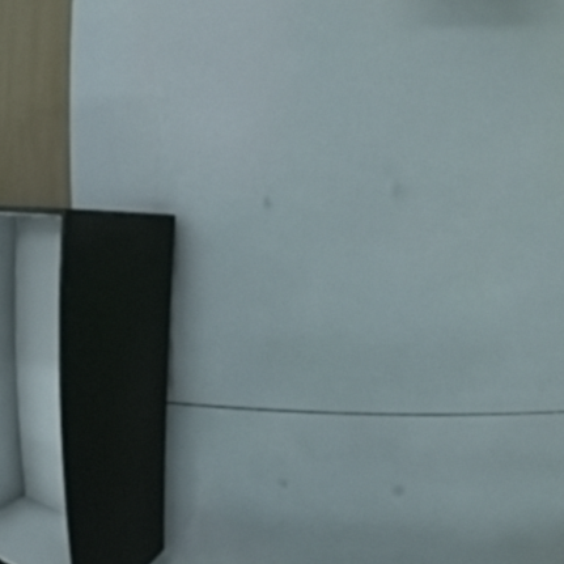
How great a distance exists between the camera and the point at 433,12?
0.518ft

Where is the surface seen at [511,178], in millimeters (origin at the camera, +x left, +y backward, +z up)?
(-77, -158, 34)

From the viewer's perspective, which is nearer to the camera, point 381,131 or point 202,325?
point 381,131

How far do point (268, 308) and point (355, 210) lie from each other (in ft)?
0.15

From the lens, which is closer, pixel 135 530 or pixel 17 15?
pixel 135 530

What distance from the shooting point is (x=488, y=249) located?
162 mm

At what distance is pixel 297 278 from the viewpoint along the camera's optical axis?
7.05 inches

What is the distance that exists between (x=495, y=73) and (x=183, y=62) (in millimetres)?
115

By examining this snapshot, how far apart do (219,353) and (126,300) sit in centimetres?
4.5

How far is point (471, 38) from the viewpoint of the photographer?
0.511 ft

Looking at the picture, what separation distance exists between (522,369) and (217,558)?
14.5 centimetres

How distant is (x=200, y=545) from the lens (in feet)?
0.65

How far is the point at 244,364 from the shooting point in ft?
0.61

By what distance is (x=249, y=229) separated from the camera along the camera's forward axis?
7.17 inches

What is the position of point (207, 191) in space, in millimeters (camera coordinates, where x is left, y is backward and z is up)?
(27, -185, 33)

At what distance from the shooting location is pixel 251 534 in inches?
7.58
